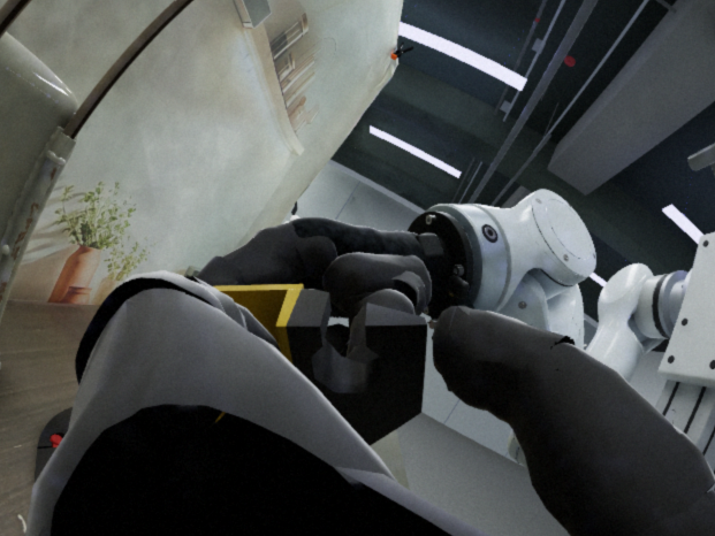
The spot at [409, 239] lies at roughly 20.3 centimetres from the camera.
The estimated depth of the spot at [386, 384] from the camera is 8.2 centimetres.
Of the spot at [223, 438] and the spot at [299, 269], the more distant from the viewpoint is the spot at [299, 269].
